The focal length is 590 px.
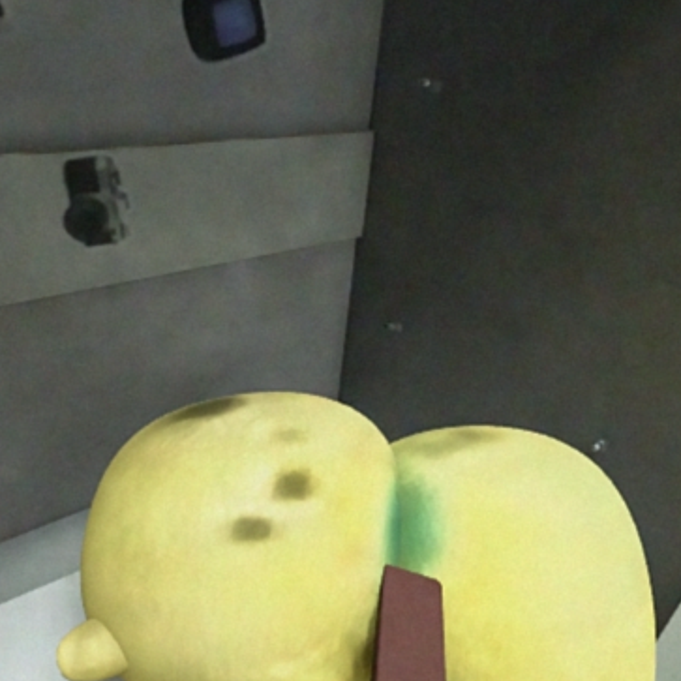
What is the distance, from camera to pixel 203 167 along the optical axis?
0.341 metres

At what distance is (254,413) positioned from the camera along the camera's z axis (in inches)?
9.39

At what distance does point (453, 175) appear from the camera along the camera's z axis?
0.371m

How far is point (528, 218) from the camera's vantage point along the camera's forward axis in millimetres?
338

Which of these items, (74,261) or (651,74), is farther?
(74,261)

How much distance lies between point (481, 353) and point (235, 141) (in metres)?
0.198

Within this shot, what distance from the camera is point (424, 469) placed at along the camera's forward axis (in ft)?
0.765

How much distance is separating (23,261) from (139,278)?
0.064m

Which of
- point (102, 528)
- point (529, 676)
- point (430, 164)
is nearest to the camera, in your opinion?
point (529, 676)

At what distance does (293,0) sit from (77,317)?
0.703ft

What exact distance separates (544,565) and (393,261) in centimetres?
26.4

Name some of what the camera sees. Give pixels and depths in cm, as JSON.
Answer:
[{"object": "yellow plush toy", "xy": [229, 516], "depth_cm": 20.1}]

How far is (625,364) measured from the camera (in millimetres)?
313

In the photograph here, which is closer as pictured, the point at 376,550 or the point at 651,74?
the point at 376,550

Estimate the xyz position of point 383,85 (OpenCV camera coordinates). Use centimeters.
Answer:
(2.7, -16.4, 39.8)

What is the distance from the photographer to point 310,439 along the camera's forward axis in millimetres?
226

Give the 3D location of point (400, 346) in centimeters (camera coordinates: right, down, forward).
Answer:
(4.4, 0.6, 44.3)

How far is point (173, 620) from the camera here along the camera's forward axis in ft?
0.623
